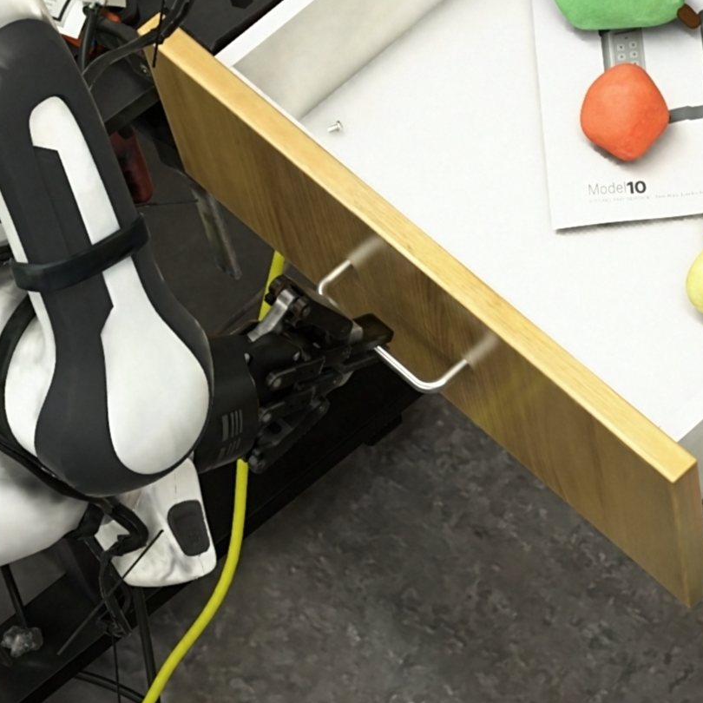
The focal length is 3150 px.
> Work out how far the orange-red toy @ (x=625, y=108) is from the camera's viewpoint.
[1] 1.0 m
[2] 1.9 m
[2]
> Depth to pixel (x=37, y=612), please.
[1] 2.6 m
[2] 12.1 m
[3] 4.3 m
[4] 7.2 m
[1]
> Out of pixel (x=5, y=423) and pixel (x=654, y=236), which one is the farther away?
[1] pixel (x=654, y=236)
[2] pixel (x=5, y=423)
[1]
> How far away from the viewer does pixel (x=480, y=31) sit?
[1] 0.5 m
[2] 2.0 m
[3] 0.8 m
[4] 1.3 m
[2]
> How far away does pixel (x=308, y=644) sit from the point where this was shot?
[1] 2.6 m
[2] 5.0 m
[3] 0.7 m
[4] 1.4 m
[1]
> distance from camera to pixel (x=199, y=432)?
[1] 0.6 m
[2] 1.6 m
[3] 0.9 m
[2]
> How far would I have to move to get from the orange-red toy @ (x=625, y=108) to pixel (x=37, y=612) in a straight line?
[1] 2.2 m
[2] 0.9 m
[3] 0.5 m
[4] 1.4 m
[2]
> How much distance separates the camera from pixel (x=195, y=143)?
[1] 3.5 m
[2] 2.0 m
[2]
